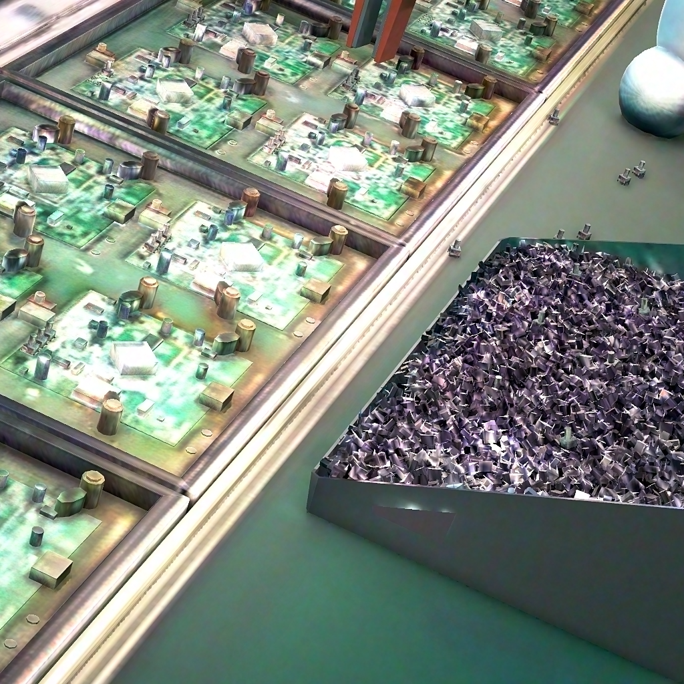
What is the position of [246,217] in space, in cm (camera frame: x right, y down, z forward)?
(-5.6, -7.3, 116.1)

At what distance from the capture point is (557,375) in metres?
1.002

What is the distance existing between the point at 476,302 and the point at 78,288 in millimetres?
213

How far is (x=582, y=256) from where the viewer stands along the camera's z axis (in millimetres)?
1160

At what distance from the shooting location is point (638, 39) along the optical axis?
161.1 centimetres

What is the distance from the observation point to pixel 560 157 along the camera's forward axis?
1.356 metres

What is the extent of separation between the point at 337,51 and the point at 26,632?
0.712m

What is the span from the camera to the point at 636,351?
1032 mm

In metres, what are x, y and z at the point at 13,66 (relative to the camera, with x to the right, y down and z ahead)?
(-0.202, -0.169, 1.219)

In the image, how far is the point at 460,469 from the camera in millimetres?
912

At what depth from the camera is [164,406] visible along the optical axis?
3.169 ft

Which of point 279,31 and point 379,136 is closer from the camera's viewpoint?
point 379,136

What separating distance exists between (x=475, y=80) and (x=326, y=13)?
0.121m

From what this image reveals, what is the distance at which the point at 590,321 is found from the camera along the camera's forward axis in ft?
3.467

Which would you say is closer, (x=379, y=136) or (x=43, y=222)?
(x=43, y=222)

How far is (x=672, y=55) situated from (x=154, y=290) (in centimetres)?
53.5

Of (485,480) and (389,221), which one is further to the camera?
(389,221)
